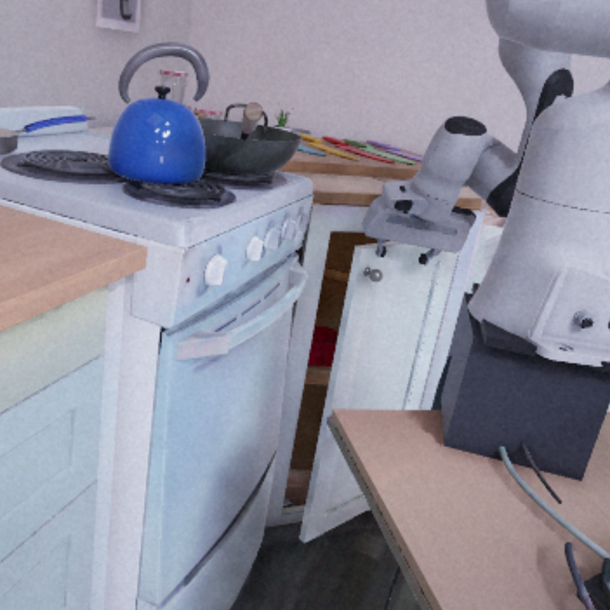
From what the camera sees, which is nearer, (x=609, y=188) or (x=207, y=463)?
(x=609, y=188)

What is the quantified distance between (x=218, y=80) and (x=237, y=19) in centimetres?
22.4

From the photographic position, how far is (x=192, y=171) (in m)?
0.908

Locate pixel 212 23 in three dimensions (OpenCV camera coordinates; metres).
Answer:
(-0.338, -1.033, 2.138)

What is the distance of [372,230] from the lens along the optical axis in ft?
3.789

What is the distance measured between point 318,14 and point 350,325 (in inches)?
49.87

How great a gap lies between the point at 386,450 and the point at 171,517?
0.424m

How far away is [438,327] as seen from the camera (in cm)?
150.4

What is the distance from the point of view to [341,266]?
88.56 inches

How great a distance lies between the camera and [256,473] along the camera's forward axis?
4.093 ft

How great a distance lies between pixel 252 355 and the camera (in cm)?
106.9

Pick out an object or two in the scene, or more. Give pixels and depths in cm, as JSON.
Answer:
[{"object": "blue kettle", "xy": [148, 138], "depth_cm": 86.0}]

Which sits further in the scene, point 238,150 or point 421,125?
point 421,125

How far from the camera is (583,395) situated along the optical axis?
647 millimetres

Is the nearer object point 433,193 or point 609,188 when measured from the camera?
point 609,188

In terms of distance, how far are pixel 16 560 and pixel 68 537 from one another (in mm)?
100

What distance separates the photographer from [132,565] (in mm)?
963

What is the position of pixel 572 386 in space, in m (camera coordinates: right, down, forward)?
(0.265, 0.079, 0.646)
